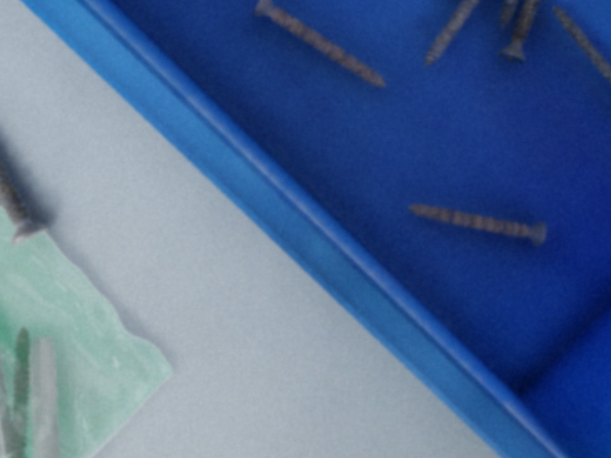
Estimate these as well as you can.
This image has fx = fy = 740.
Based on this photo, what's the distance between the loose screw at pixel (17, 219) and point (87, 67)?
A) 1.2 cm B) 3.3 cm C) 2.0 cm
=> B)
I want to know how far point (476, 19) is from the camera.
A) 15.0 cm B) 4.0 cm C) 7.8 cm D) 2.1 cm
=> A)
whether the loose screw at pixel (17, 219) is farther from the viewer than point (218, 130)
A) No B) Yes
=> B)
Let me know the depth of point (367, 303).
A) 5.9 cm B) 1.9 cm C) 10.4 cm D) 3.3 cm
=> C)
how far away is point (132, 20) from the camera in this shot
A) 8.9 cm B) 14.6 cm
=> B)
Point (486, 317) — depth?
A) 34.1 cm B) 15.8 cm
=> B)
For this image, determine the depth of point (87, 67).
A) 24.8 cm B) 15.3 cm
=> B)
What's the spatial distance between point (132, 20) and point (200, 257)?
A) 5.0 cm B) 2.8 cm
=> A)
